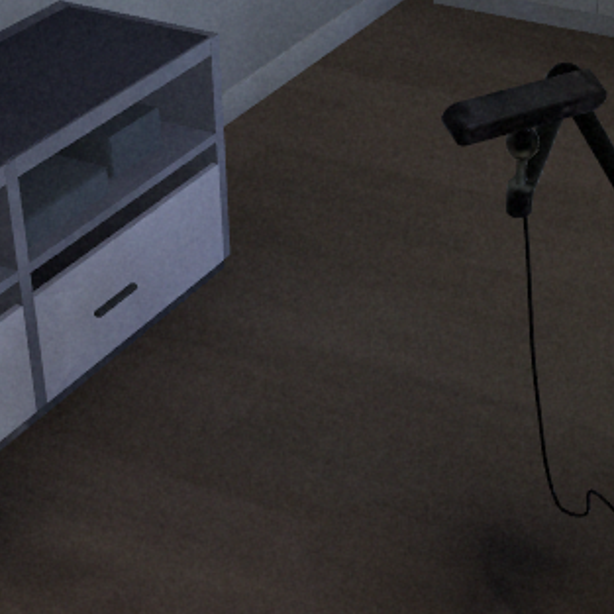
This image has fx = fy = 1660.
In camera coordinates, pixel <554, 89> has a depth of 5.3 feet.
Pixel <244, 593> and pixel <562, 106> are 5.4 feet apart.
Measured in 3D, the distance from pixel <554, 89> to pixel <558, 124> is 0.6 feet.
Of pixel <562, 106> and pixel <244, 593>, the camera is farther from pixel <244, 593>.
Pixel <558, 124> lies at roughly 5.8 feet from the camera.
